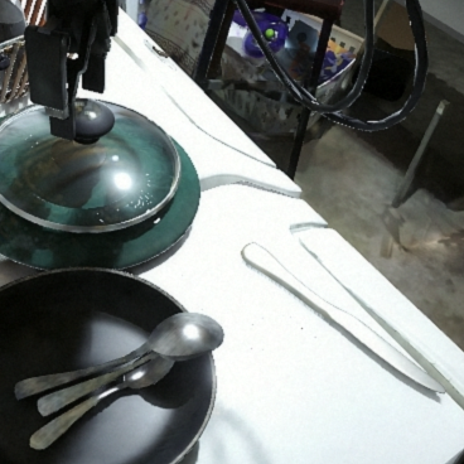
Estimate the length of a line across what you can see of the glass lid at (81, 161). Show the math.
True size: about 12.6 cm
Edges: (81, 97), (81, 233)
Size in pixels = 233 - 97 = 136 px
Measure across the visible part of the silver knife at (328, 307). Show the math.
True size: about 22.5 cm
Edges: (243, 247), (446, 390)
Size in pixels = sqrt((446 - 243)^2 + (390 - 247)^2) = 248 px
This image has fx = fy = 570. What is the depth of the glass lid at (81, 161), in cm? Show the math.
Depth = focal length * true size / size in pixels = 570 * 12.6 / 136 = 52.8 cm
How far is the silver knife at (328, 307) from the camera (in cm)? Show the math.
Depth = focal length * true size / size in pixels = 570 * 22.5 / 248 = 51.7 cm
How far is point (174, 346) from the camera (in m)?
0.433
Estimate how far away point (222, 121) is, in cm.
80.1
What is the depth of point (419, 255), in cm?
197.2
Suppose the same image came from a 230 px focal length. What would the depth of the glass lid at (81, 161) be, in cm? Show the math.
Depth = focal length * true size / size in pixels = 230 * 12.6 / 136 = 21.3 cm
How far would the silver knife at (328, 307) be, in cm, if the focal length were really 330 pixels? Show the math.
Depth = focal length * true size / size in pixels = 330 * 22.5 / 248 = 29.9 cm
